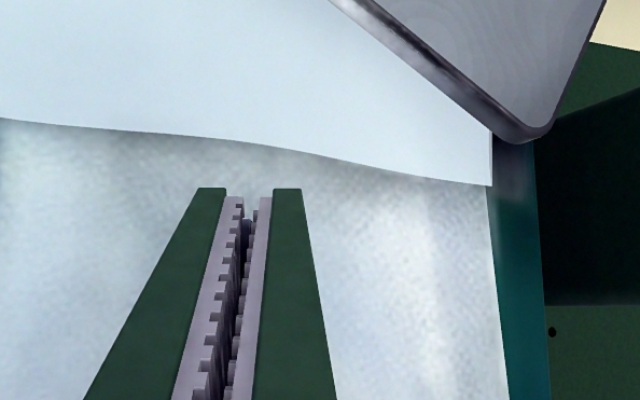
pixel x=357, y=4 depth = 15 cm
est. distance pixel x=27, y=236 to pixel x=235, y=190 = 5 cm
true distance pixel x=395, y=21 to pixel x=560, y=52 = 5 cm
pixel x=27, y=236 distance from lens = 12 cm
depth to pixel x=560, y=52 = 17 cm
